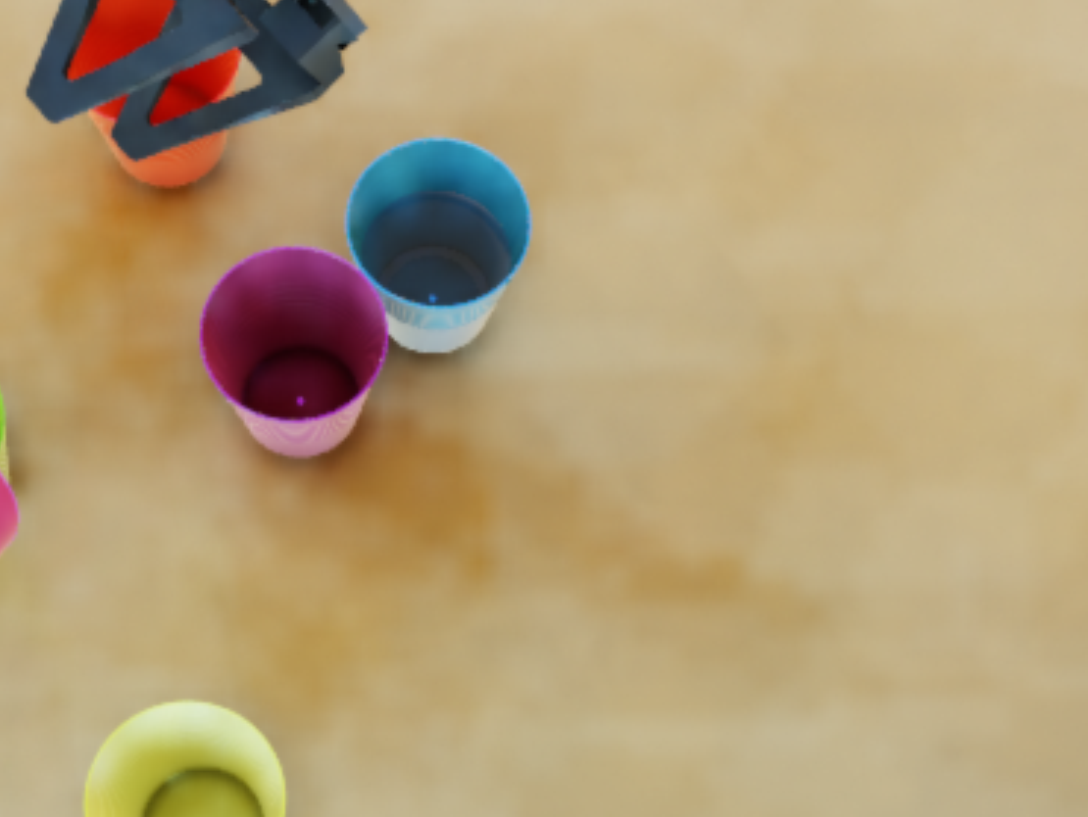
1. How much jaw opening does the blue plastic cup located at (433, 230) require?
About 77 mm
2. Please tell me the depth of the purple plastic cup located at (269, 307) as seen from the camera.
About 873 mm
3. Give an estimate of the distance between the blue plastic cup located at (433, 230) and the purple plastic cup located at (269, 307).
About 78 mm
